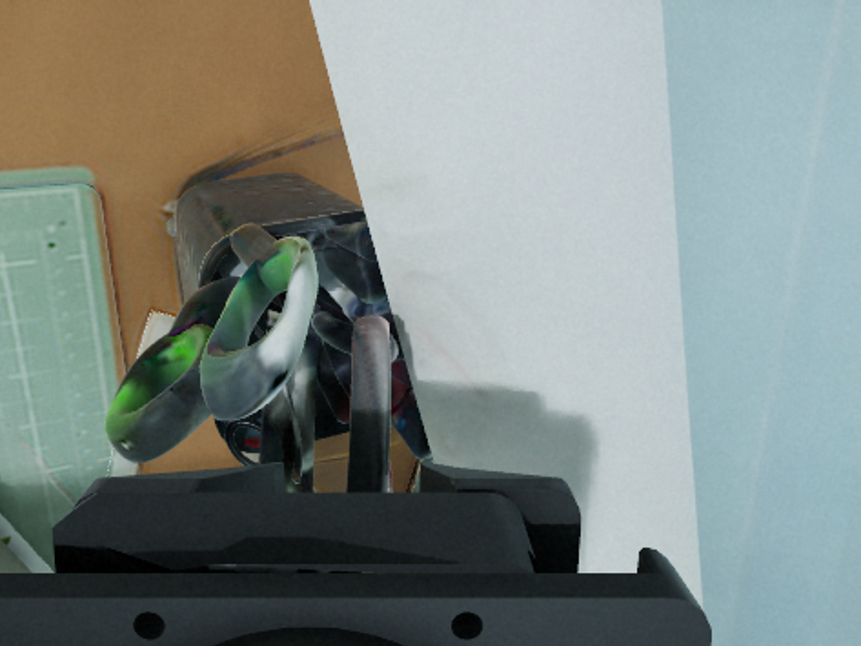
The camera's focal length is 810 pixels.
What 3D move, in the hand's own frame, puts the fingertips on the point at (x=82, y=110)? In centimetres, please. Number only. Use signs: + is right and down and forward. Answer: [-11.3, -9.5, 14.4]
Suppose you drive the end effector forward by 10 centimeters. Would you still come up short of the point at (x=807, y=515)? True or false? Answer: false
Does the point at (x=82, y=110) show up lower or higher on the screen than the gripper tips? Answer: higher
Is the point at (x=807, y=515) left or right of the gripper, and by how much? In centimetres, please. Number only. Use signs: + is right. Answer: 14.7
